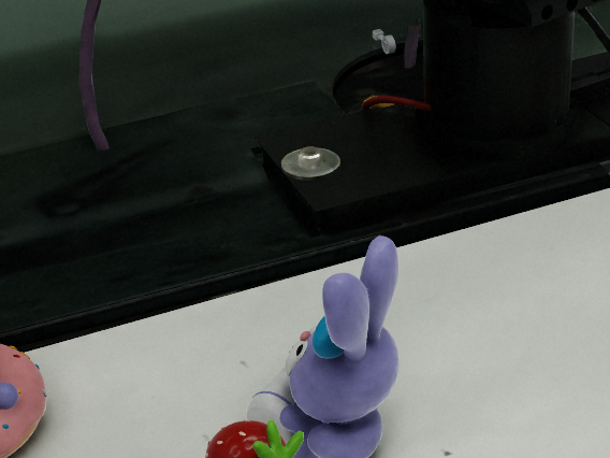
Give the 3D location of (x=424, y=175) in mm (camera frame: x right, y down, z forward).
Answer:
(49, -22, 555)

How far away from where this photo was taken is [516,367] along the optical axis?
1.520 ft

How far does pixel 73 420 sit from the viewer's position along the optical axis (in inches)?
17.66

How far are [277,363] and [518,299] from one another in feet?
0.310

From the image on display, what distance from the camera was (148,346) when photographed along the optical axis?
0.482 meters

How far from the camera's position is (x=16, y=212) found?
1.847ft

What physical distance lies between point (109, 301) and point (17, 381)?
0.078 m

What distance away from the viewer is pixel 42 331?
0.505m

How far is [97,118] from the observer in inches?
23.76

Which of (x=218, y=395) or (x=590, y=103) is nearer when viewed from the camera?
(x=218, y=395)

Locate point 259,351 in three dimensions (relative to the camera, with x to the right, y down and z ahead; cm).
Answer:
(-1.6, 4.4, 47.7)

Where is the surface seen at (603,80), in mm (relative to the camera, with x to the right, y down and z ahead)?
(130, -65, 593)

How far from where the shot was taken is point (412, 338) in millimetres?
480

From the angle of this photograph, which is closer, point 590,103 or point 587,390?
point 587,390

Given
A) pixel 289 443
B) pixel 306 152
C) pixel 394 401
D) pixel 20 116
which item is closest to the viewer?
pixel 289 443

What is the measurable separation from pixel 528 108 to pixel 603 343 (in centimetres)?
12.4

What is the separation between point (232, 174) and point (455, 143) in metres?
0.097

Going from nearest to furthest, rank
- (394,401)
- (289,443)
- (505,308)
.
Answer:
(289,443) → (394,401) → (505,308)

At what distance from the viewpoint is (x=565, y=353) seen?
18.46 inches

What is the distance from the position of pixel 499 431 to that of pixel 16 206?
23.9cm

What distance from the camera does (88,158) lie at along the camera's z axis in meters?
0.598

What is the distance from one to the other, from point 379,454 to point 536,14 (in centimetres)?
19.0

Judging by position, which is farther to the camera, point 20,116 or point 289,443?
point 20,116
